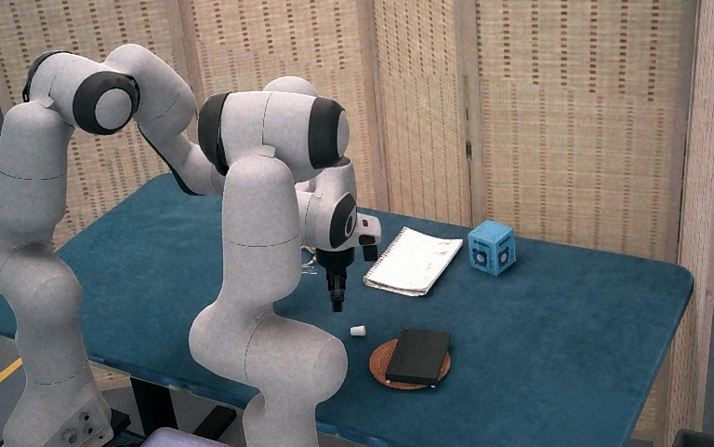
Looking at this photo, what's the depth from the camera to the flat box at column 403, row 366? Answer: 2.1 m.
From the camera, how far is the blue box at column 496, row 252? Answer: 2.3 m.
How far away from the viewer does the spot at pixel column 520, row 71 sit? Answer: 2.5 m.
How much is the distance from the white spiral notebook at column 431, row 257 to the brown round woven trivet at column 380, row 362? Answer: 0.4 m.
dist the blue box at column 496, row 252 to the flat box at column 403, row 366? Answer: 0.4 m.
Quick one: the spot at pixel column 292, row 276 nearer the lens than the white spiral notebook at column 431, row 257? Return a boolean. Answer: True
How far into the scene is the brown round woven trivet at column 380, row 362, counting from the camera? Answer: 2.1 m.
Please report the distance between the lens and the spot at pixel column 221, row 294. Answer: 1.6 m.
